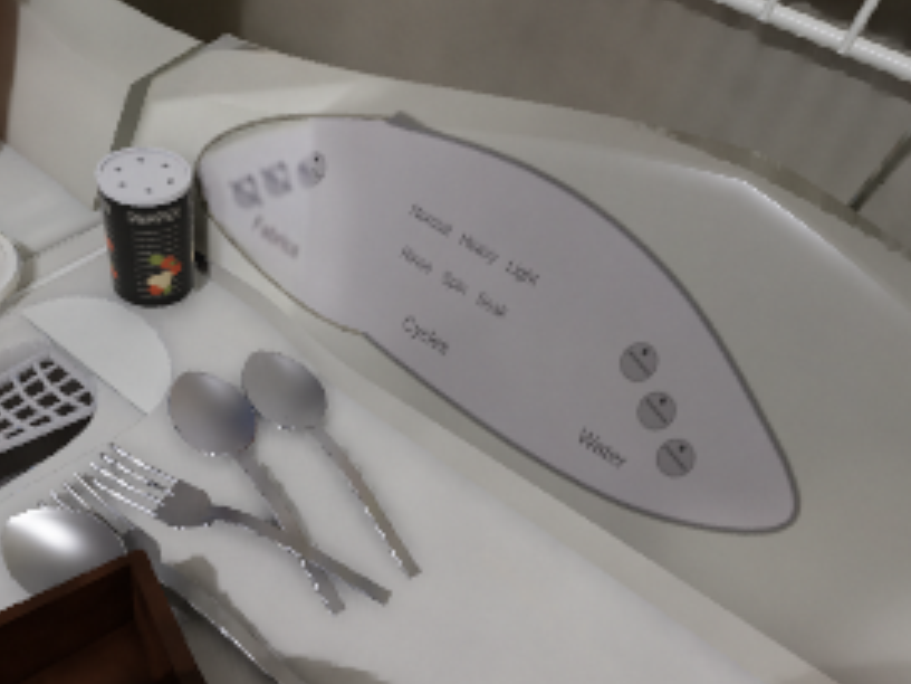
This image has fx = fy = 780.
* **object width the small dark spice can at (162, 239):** 5.0 cm
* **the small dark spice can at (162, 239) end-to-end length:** 9.5 cm
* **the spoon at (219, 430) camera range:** 43.2 cm
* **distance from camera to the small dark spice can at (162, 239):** 45.1 cm
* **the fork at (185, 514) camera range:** 39.4 cm
